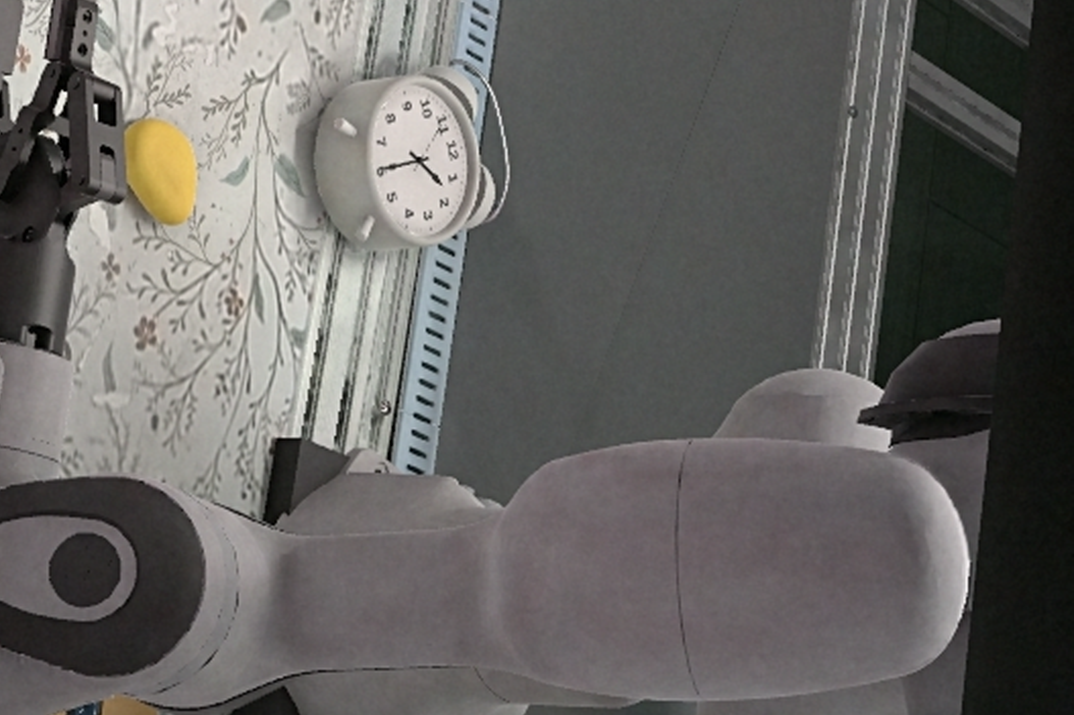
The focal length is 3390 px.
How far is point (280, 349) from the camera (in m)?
2.026
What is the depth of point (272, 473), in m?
2.008
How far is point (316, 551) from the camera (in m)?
1.574
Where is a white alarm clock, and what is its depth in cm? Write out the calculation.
Position in the image: (402, 178)
Endpoints: (392, 77), (431, 246)
Size in the image = √((431 − 392)² + (246 − 77)²) = 173 px
True size ≈ 10.6 cm
Distance from the camera = focal length × true size ÷ size in the image = 3390 × 10.6 ÷ 173 = 207.7 cm
